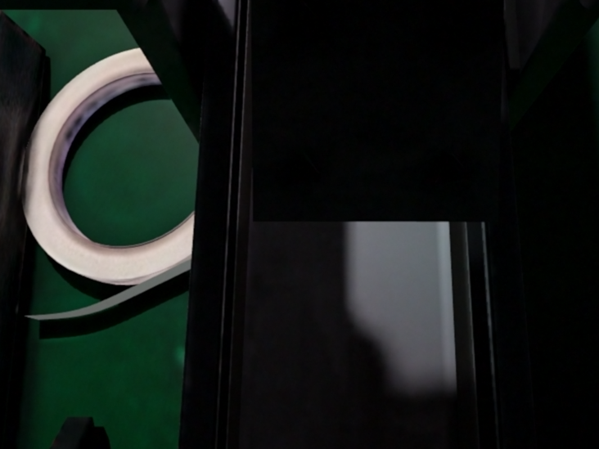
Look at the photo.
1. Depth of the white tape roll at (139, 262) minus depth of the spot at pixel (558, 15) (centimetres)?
15.9 cm
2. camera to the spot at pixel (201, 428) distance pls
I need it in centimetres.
11.1 cm
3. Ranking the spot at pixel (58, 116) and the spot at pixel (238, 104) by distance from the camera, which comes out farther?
The spot at pixel (58, 116)
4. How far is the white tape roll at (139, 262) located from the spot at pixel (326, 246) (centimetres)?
12.5 cm
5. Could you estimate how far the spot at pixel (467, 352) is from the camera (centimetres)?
15.1 cm
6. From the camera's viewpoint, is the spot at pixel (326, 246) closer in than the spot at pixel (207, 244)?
No
